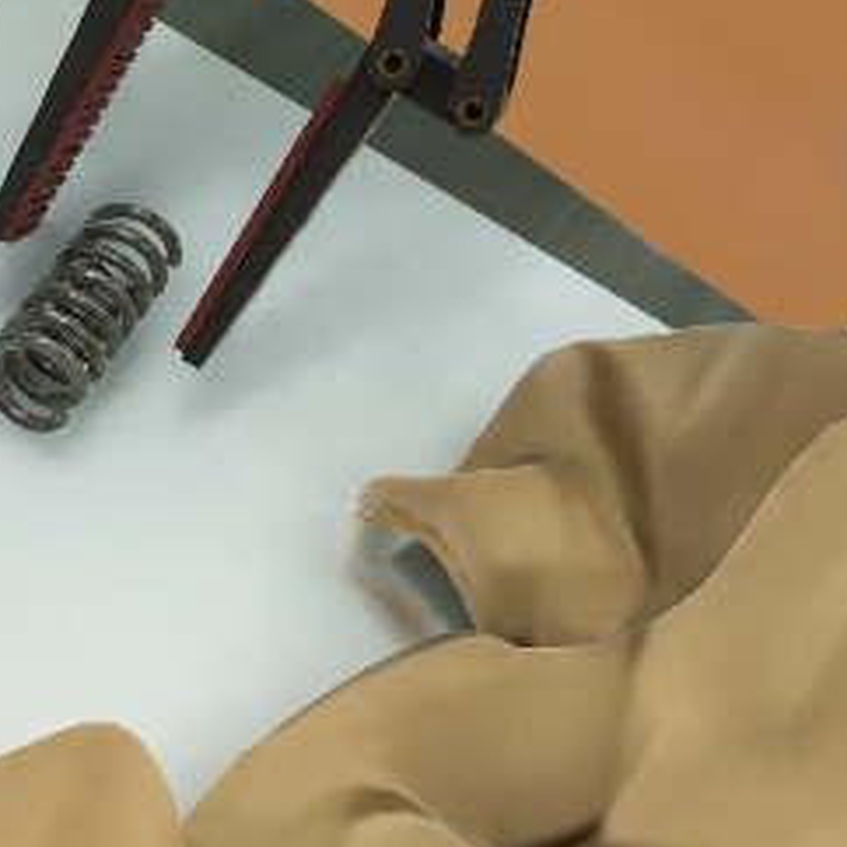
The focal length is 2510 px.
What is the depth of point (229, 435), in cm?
57.7
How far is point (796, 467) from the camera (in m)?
0.483
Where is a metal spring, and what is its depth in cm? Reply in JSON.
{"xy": [120, 323], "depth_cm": 57.0}
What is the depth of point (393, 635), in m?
0.556
